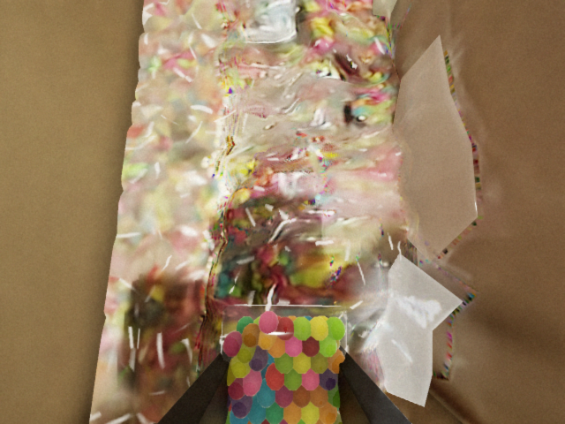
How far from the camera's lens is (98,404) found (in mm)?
108

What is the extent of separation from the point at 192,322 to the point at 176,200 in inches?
3.40

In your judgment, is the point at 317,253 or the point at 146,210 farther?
the point at 146,210

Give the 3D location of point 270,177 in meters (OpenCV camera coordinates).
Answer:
(-0.009, -0.026, 0.127)

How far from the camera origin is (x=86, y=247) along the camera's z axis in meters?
0.118

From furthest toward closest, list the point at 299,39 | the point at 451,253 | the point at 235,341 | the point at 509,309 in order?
the point at 299,39, the point at 451,253, the point at 509,309, the point at 235,341

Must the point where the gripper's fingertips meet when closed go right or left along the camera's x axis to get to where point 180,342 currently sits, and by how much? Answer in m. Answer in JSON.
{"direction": "left", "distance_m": 0.065}

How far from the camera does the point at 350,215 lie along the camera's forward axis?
0.117m

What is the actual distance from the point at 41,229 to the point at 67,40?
0.391ft

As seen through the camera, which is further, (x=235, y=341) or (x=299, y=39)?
(x=299, y=39)

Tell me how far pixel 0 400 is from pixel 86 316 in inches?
1.57

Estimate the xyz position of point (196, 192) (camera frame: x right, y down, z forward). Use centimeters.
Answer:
(-6.5, -1.5, 13.0)

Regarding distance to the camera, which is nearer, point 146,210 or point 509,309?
point 509,309

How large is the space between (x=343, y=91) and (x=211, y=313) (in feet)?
0.664

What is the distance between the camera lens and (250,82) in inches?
5.84

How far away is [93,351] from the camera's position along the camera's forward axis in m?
0.119

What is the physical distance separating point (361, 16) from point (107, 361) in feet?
1.173

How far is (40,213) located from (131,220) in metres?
0.040

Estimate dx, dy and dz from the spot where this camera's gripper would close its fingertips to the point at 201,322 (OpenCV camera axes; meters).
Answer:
(-0.051, 0.009, 0.036)

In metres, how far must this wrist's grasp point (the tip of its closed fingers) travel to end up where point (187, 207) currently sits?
0.110

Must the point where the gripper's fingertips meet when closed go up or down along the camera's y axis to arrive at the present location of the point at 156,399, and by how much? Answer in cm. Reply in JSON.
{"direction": "down", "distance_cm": 5.6}

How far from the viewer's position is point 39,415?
0.303 ft

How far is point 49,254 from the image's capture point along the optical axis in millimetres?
100

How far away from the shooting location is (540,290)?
0.255 ft

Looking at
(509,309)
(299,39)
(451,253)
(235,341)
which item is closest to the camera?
(235,341)

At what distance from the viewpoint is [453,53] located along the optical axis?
0.379ft

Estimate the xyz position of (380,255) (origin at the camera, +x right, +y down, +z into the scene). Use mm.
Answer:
(68, 30, 119)
